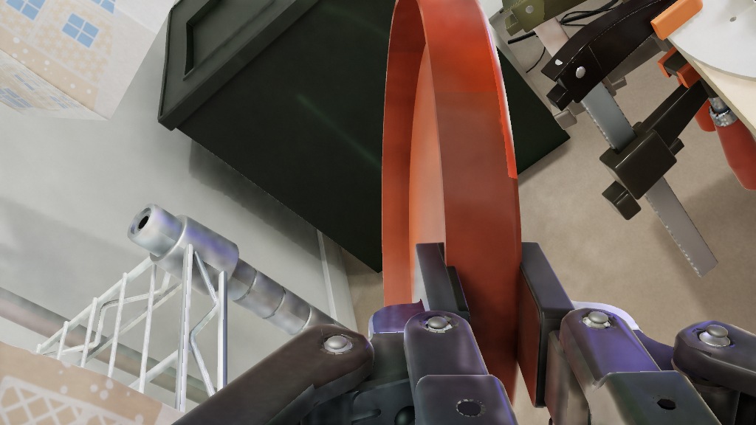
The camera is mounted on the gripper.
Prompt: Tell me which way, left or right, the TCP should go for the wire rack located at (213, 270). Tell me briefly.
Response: Looks like left.

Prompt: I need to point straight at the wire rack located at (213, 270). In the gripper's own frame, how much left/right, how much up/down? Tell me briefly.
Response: You'd move 11.2 cm left and 10.6 cm down.

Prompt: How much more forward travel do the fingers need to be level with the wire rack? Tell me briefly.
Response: 23.4 cm in the pointing direction.

